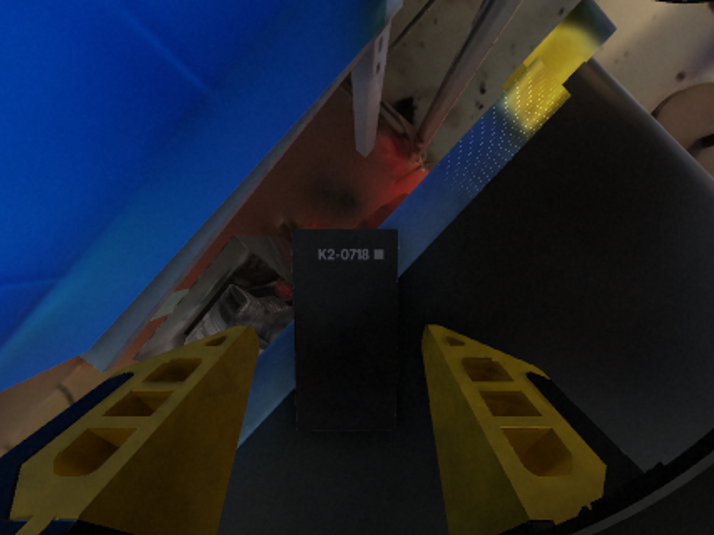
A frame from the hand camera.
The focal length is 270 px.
If you measured straight from the spot at (270, 336) to the spot at (25, 259) with a ruler, what would you get? (Unit: millimetres) 417 millimetres
Judging from the image, how far is the spot at (351, 22) from the spot at (163, 343)? (Unit: millimetres) 722 millimetres
How far back from the lens is the spot at (270, 336)? (Unit: millimetres) 563 millimetres
In this picture, how far from the camera is the spot at (351, 22)? (Unit: millimetres) 242 millimetres
Would you say the spot at (497, 400) or the spot at (52, 119) is farther from the camera? the spot at (52, 119)
how far away is the spot at (163, 343) from the camera in this shot
(Unit: millimetres) 641 millimetres
